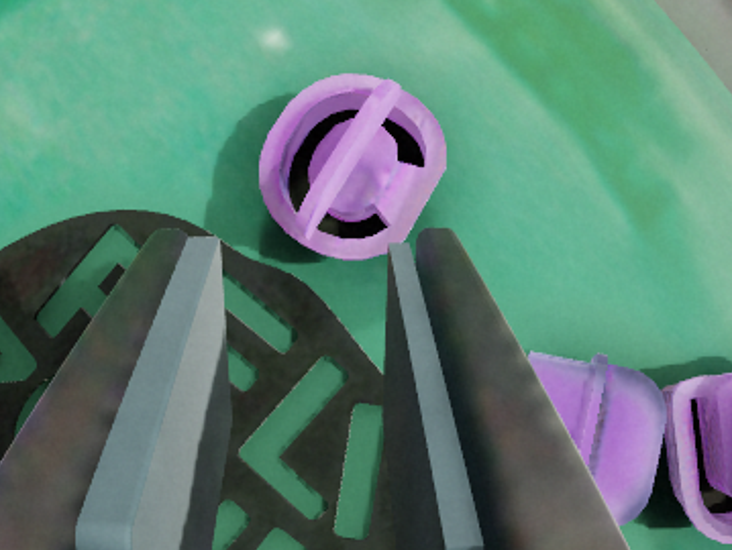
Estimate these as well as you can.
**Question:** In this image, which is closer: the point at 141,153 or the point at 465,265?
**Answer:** The point at 465,265.

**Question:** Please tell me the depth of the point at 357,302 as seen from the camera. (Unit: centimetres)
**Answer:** 13.4cm.

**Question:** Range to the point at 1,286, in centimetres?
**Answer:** 13.6cm.

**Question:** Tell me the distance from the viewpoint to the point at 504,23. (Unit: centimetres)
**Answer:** 13.6cm.

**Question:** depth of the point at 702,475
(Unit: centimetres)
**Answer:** 12.7cm.

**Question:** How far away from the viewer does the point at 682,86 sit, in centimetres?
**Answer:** 13.4cm.

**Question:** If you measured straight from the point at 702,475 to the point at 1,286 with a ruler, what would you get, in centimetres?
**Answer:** 12.8cm.

